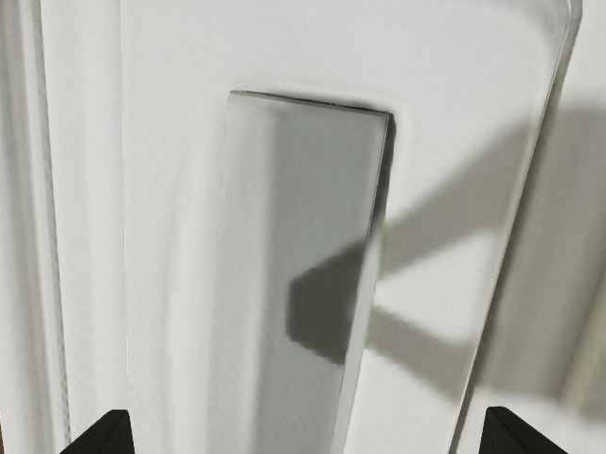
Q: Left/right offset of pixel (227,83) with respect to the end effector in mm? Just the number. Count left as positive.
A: +14
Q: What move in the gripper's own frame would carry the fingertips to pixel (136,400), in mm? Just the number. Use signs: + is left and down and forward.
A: (+42, +33, +47)
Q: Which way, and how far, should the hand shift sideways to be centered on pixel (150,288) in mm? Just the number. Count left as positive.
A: +35
